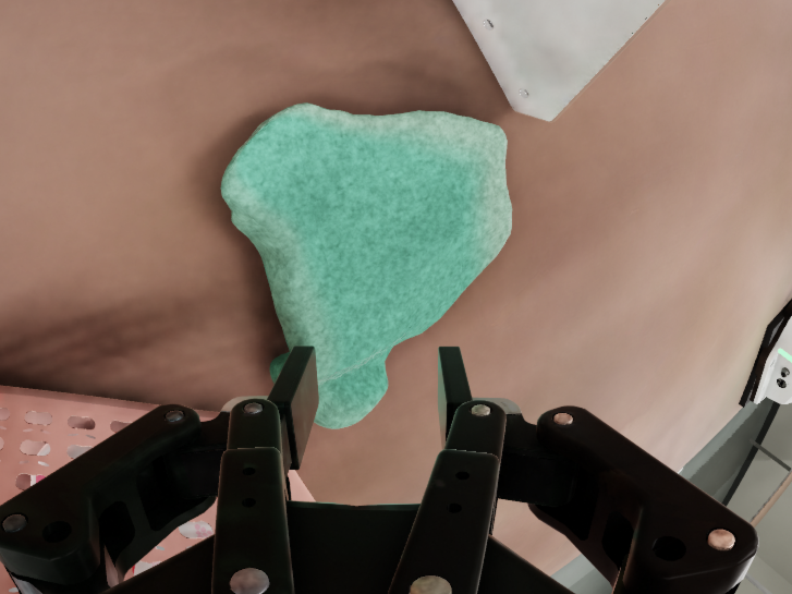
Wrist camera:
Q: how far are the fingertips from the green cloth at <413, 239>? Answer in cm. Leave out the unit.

10.3

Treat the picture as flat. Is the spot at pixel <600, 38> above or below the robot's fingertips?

above

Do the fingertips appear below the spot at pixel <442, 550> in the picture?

no

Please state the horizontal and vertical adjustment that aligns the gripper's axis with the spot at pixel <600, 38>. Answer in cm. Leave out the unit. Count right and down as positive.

8.2, -11.2

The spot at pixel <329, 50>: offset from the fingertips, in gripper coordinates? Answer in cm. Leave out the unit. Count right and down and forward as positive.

-2.6, -11.1, 8.8

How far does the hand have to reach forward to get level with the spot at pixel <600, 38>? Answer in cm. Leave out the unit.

4.2

